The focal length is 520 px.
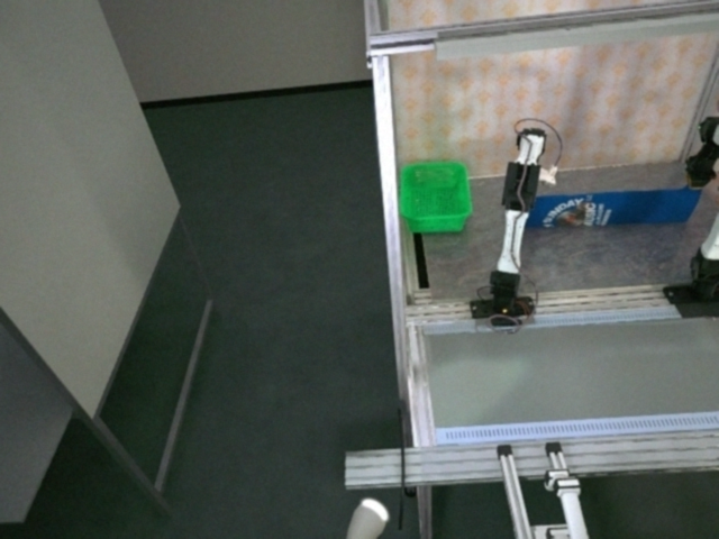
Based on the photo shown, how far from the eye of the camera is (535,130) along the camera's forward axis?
1.611 m

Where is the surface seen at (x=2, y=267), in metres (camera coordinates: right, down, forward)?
(-0.855, -0.004, 1.258)

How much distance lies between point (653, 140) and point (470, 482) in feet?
5.424

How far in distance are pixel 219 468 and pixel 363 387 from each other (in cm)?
71.1

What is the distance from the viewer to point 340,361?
8.431ft

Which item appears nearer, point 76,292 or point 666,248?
point 76,292

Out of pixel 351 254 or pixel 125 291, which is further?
pixel 351 254

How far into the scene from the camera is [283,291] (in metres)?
2.973

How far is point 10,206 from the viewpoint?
1.300 meters

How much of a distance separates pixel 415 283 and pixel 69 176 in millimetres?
1157

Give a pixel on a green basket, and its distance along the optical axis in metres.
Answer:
(462, 204), 2.038 metres

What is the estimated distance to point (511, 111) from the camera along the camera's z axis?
2.074 m

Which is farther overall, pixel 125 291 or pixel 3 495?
pixel 125 291

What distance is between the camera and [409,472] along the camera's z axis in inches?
51.82

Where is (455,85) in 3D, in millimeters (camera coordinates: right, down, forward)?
(366, -700, 2002)

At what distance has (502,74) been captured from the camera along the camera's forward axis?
77.73 inches

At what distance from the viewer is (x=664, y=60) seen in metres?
1.941

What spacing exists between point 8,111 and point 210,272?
1884 mm
